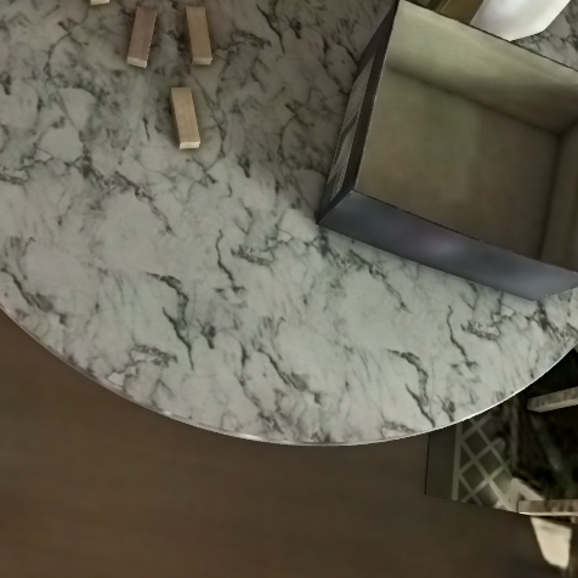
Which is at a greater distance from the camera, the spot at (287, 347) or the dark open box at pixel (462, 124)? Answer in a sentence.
The dark open box at pixel (462, 124) lies farther out.
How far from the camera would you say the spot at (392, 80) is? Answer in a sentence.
That's 100.2 centimetres.
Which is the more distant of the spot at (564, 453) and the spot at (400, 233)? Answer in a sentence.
The spot at (564, 453) is farther.
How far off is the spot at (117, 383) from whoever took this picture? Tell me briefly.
About 78.6 centimetres.
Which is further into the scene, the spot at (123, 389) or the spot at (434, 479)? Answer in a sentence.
I'd go with the spot at (434, 479).
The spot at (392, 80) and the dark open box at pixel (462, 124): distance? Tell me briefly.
Approximately 11.0 centimetres.
